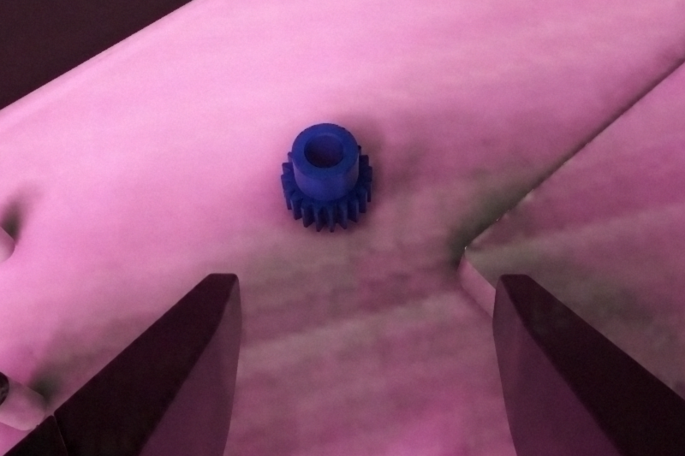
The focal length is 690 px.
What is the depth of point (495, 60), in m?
0.193
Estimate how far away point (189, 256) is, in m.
0.163
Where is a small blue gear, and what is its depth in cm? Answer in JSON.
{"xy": [324, 188], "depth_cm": 15.4}
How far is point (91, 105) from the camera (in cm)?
18.7
